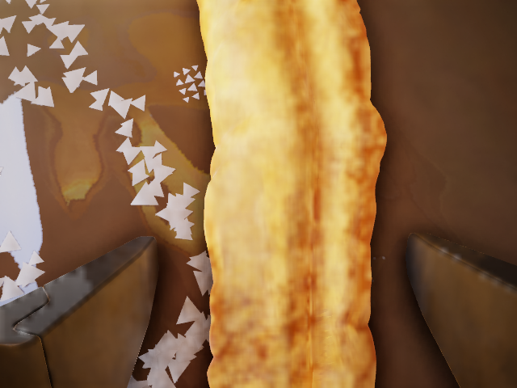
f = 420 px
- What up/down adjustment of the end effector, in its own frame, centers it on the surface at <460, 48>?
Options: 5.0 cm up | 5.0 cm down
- 5.0 cm up
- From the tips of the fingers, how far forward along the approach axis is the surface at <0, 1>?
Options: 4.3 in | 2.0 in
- 2.0 in
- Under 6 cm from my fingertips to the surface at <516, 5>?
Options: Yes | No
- No
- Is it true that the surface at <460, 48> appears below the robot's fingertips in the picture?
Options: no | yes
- no
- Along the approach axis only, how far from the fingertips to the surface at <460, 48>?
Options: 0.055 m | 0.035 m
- 0.035 m
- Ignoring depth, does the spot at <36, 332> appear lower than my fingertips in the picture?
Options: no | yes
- yes
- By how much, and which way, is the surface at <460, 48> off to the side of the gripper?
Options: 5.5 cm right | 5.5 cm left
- 5.5 cm right
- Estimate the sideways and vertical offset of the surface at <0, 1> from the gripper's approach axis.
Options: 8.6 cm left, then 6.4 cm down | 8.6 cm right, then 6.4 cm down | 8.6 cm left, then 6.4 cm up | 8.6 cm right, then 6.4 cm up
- 8.6 cm left, then 6.4 cm up
